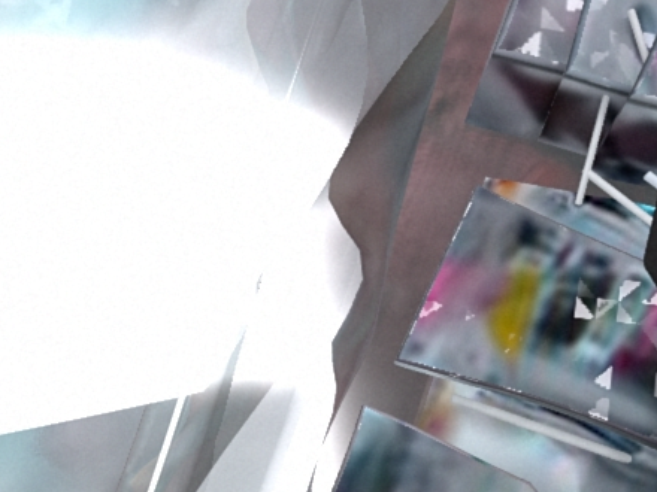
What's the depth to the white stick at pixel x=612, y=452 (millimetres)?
283

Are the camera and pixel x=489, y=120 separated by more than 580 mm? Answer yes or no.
No.

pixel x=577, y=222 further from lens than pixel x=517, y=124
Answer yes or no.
No.

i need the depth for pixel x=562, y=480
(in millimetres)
288

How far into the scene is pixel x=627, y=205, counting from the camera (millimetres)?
299

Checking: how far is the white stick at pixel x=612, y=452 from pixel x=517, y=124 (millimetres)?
131

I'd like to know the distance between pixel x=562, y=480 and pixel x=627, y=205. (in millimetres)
93

